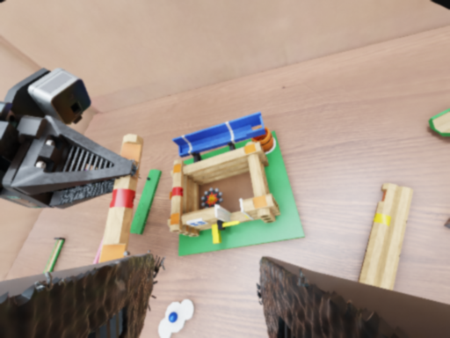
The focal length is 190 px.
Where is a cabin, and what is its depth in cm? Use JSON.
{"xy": [257, 198], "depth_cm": 30.5}
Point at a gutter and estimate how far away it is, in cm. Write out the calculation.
Pixel: (241, 125)
Opposite edges: (178, 147), (263, 122)
Apparent span = sqrt((263 - 178)**2 + (147 - 122)**2) = 89 px
Actual span ~ 18.7 cm
Distance from the camera = focal length * actual span / apparent span = 190 * 18.7 / 89 = 39.9 cm
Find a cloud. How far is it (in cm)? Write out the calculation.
Pixel: (185, 312)
Opposite edges: (160, 335), (190, 299)
Apparent span = sqrt((190 - 160)**2 + (335 - 299)**2) = 47 px
Actual span ~ 8.2 cm
Distance from the camera = focal length * actual span / apparent span = 190 * 8.2 / 47 = 33.1 cm
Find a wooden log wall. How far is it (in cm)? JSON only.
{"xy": [381, 244], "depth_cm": 26.2}
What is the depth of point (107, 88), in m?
0.707
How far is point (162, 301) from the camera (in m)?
0.373
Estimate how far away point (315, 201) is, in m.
0.339
